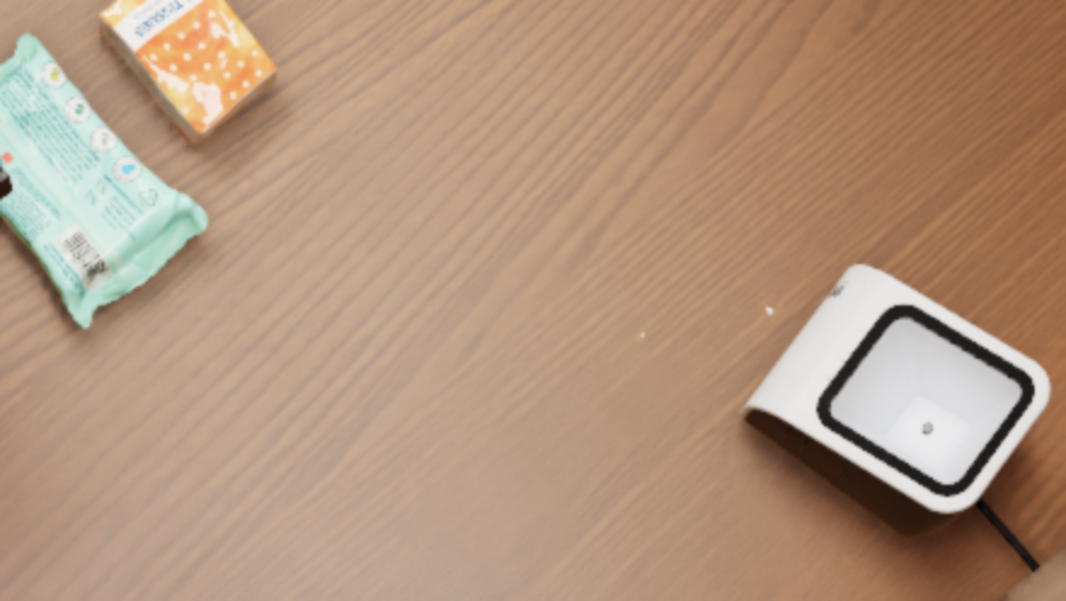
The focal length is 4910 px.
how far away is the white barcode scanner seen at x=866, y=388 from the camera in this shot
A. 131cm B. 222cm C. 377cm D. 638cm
B
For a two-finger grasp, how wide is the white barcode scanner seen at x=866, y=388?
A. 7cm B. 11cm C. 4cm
B
